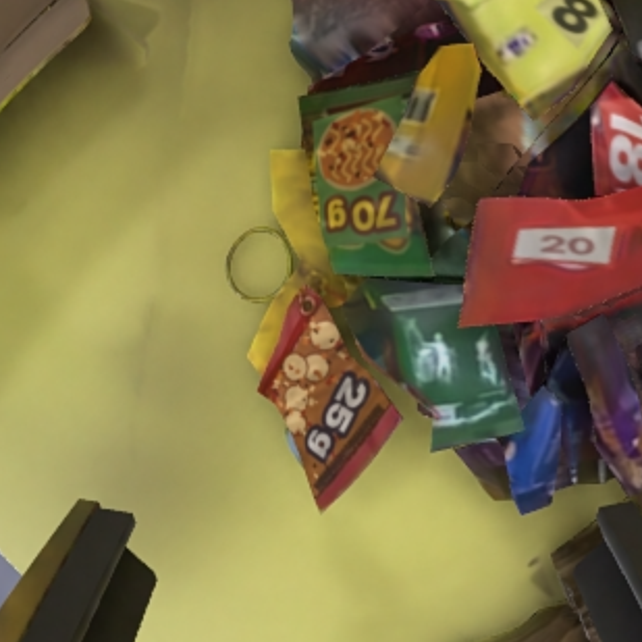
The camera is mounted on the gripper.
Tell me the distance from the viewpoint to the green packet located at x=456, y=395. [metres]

0.138 m

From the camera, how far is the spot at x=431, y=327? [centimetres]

14.1 cm

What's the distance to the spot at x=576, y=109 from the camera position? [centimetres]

11.2 cm

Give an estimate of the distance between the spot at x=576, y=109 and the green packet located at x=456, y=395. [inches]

3.5 in

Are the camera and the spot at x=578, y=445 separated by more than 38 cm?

no

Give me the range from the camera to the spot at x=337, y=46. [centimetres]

14.2 cm

